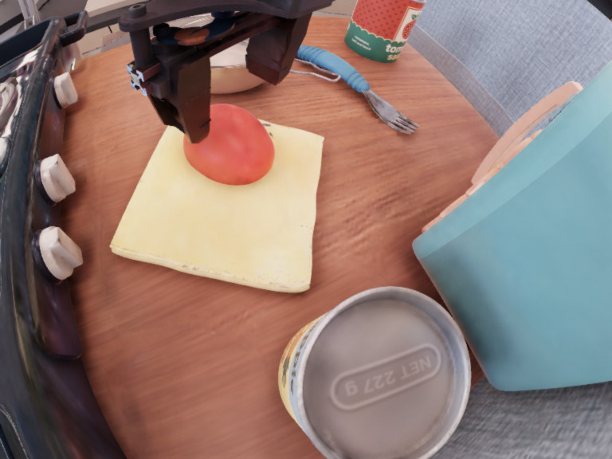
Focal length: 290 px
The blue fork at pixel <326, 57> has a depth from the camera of 21.8 centimeters.
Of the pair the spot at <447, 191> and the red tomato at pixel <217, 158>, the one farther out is the spot at <447, 191>.
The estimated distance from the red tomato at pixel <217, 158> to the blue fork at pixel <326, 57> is 14.8 centimeters.
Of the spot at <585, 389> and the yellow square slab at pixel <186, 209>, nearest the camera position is the spot at <585, 389>.
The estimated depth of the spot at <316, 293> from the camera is 14.8 centimeters.
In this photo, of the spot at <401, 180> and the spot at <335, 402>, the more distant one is the spot at <401, 180>.
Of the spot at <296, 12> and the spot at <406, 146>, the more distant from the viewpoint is the spot at <406, 146>.
